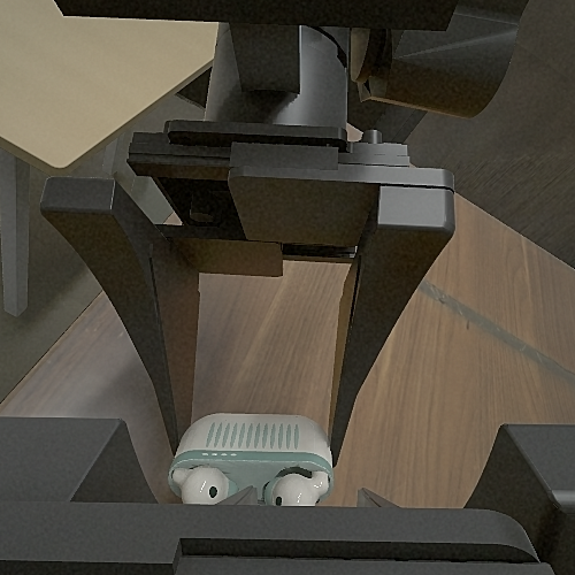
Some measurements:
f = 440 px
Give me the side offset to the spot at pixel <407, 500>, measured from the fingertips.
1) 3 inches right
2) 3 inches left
1
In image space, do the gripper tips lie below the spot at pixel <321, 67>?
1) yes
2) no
1
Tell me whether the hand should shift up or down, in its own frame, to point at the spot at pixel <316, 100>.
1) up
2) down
1
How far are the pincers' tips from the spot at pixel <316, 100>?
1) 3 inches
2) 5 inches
2
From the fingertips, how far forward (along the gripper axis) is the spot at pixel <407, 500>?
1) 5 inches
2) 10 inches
1
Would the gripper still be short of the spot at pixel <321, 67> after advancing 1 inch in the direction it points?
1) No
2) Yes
2
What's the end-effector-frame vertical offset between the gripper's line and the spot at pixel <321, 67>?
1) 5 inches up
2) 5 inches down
1
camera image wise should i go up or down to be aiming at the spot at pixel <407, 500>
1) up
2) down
2
